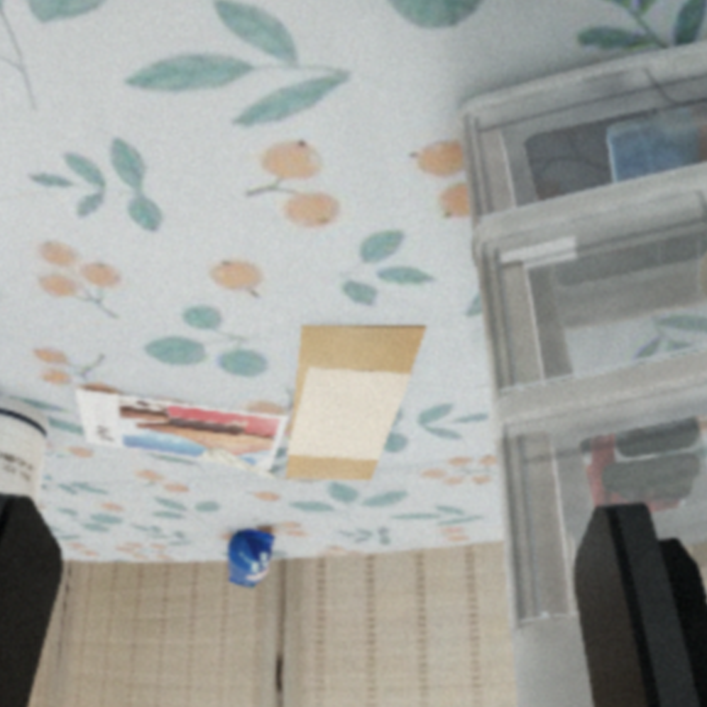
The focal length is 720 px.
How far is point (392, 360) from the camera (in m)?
0.401
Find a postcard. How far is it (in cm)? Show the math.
Location: (143, 429)
Opposite edges: (80, 417), (278, 443)
Span in the image = √((278 - 80)² + (443 - 417)²) = 200 px
Physical span ≈ 14.0 cm
Depth = focal length · physical span / span in the image = 720 · 14.0 / 200 = 50.4 cm
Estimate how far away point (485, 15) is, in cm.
22.7
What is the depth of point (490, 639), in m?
0.818
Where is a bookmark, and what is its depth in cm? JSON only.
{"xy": [368, 390], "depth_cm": 42.7}
